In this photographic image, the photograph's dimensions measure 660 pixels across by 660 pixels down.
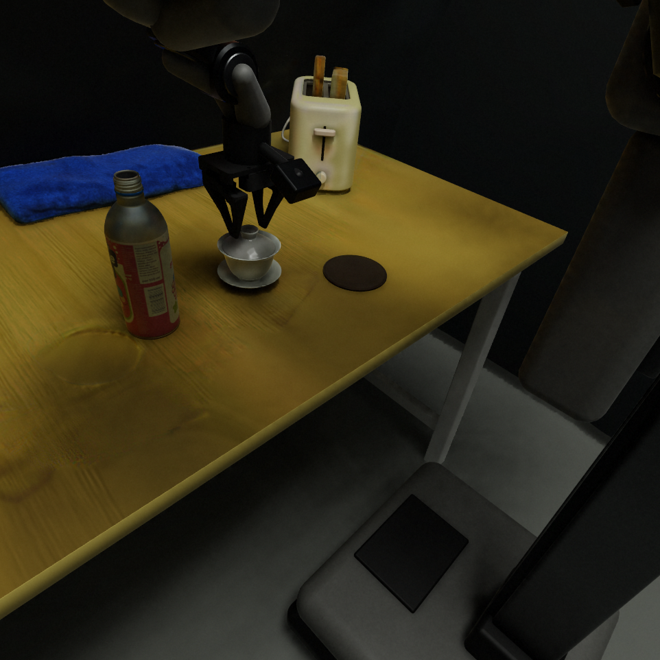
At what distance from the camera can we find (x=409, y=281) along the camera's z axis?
73.9cm

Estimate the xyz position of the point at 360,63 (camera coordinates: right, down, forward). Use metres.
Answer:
(0.081, -0.710, 1.277)

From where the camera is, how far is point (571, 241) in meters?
1.312

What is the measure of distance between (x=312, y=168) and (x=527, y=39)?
2.330ft

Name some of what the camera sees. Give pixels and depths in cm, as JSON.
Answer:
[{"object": "dark brown round coaster", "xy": [352, 276], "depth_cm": 72.7}, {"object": "bottle", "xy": [124, 230], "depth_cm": 49.3}, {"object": "white teacup", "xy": [249, 266], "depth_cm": 64.8}]

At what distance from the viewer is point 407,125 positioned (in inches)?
59.26

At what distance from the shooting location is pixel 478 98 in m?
1.326

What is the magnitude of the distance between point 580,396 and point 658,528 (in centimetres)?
18.4

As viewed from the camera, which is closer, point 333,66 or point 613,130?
point 613,130

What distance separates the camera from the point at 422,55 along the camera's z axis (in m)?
1.367

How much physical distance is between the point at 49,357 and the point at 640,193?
1.986 ft

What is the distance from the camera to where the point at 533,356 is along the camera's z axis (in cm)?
50.4

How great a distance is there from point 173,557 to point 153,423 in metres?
0.786

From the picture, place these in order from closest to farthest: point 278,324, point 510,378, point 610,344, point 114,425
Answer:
point 610,344 < point 114,425 < point 278,324 < point 510,378

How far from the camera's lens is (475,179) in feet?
4.709

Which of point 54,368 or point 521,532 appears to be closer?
point 54,368

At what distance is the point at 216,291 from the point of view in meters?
0.673

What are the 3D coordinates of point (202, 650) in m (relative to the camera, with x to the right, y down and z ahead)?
(-0.263, 0.658, 0.980)
